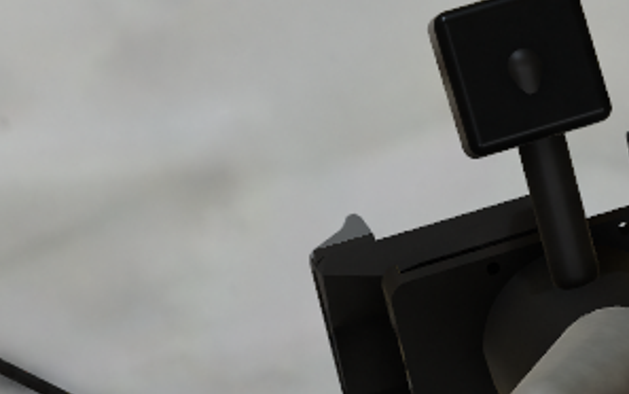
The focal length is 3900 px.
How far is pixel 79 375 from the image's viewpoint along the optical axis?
1.822m

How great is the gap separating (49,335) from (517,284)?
0.740 metres

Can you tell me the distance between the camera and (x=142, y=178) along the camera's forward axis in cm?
187.0

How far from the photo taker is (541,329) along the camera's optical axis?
1092 mm

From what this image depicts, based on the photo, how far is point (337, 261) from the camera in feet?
3.723

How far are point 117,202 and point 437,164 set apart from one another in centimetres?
15.4

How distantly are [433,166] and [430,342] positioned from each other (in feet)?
2.427

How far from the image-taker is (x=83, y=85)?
1.897 meters

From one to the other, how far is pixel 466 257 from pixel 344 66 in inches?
30.57

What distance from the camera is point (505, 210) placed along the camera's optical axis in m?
1.139

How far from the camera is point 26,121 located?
189.0 centimetres

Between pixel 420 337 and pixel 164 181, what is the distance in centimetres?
75.3

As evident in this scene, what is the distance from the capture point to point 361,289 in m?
1.131

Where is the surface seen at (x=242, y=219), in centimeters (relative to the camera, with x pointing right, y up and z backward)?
(-3.4, -1.1, -185.6)

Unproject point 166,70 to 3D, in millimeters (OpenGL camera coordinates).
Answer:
(-72, 61, -1898)

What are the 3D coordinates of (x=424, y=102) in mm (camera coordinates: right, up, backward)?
(53, 45, -1880)

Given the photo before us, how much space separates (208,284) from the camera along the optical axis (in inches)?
72.45

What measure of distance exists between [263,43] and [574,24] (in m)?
0.823
